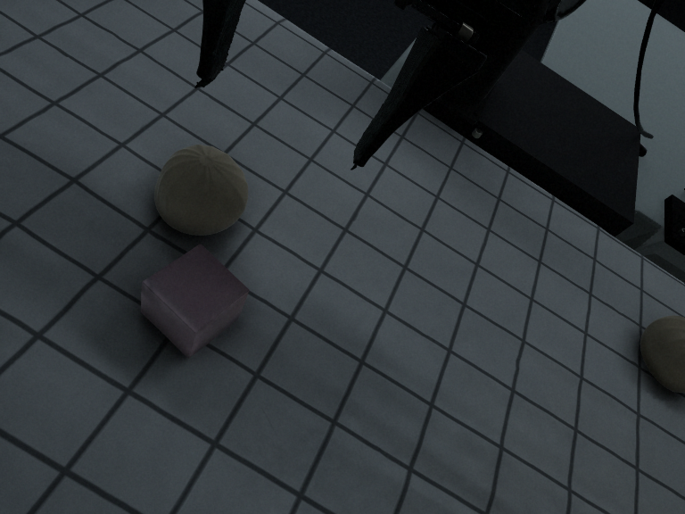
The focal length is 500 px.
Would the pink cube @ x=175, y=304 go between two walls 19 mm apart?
nope
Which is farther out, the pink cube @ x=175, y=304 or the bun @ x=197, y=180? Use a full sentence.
Out of the pink cube @ x=175, y=304 and the bun @ x=197, y=180, the one further from the camera is the bun.
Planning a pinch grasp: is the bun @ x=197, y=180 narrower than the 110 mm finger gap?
yep
